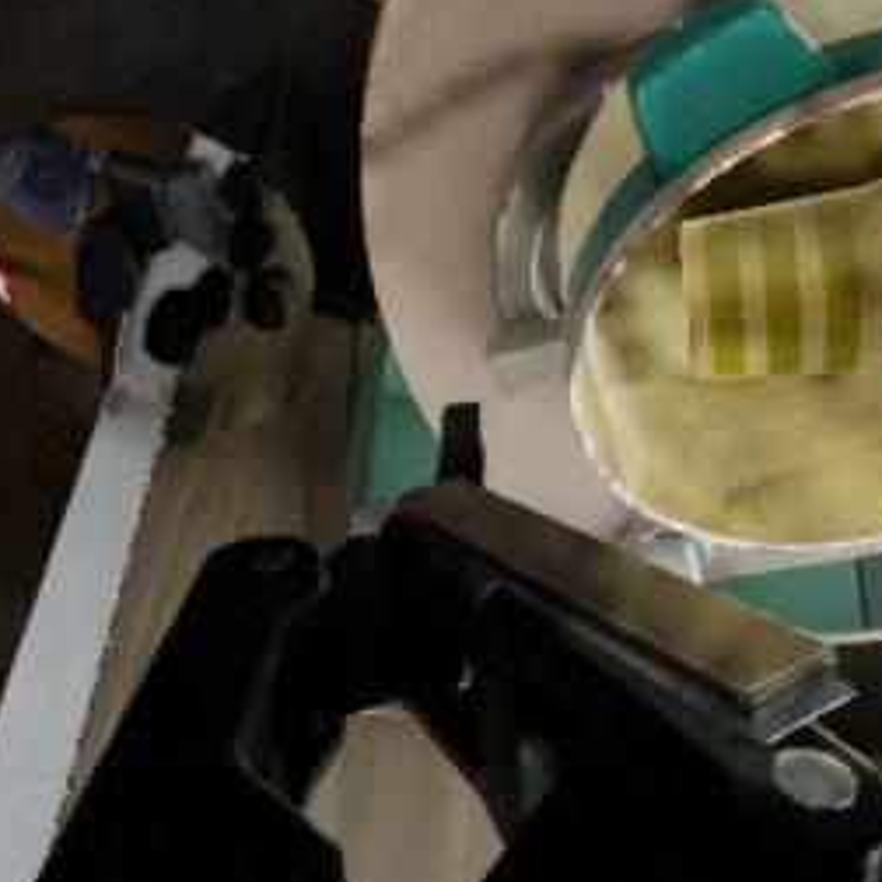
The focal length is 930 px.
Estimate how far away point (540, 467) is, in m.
0.338
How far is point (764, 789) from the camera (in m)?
0.066
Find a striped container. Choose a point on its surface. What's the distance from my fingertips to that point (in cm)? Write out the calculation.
Where the fingertips would meet: at (684, 423), depth ≈ 16.6 cm
Striped container: at (796, 302), depth ≈ 20.0 cm
Forward = object depth - fingertip depth = 20.0 - 16.6 = 3.4 cm
Right of the fingertips ≈ 3.1 cm
Down from the fingertips ≈ -2.6 cm
Total distance = √(forward² + right² + down²) = √(3.4² + 3.1² + (-2.6)²) = 5.3 cm
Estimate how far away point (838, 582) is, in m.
1.390
